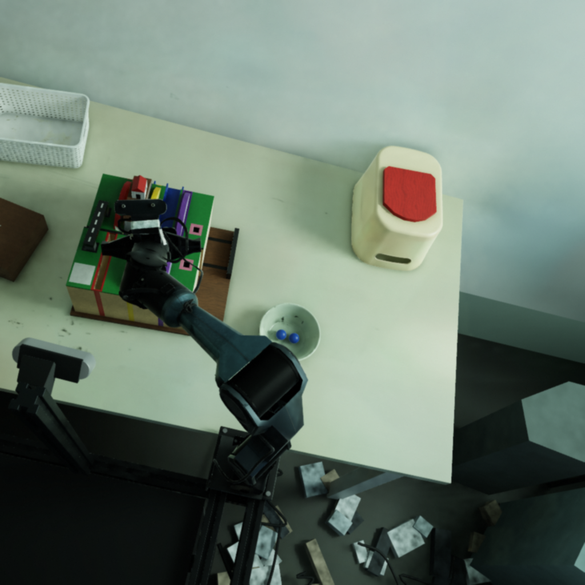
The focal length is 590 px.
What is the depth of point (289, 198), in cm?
139.0
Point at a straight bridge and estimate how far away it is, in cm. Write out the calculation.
Pixel: (92, 231)
Edges: (88, 249), (105, 201)
Size in pixels = sqrt((105 - 88)^2 + (249 - 201)^2) = 51 px
Physical size ≈ 10.0 cm
Distance from the camera = focal length * physical size / size in pixels = 590 * 10.0 / 51 = 115.7 cm
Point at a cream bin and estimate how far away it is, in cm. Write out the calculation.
Pixel: (384, 236)
Edges: (395, 269), (399, 146)
Size in pixels = sqrt((399 - 395)^2 + (269 - 146)^2) = 123 px
Physical size ≈ 27.7 cm
Distance from the camera = focal length * physical size / size in pixels = 590 * 27.7 / 123 = 132.9 cm
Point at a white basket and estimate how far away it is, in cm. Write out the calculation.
Pixel: (22, 136)
Edges: (37, 164), (46, 89)
Size in pixels = sqrt((46 - 37)^2 + (164 - 89)^2) = 76 px
Physical size ≈ 16.4 cm
Distance from the camera = focal length * physical size / size in pixels = 590 * 16.4 / 76 = 127.3 cm
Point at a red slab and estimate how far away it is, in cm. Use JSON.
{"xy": [411, 185], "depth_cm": 127.6}
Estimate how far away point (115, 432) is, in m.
1.810
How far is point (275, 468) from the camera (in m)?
1.101
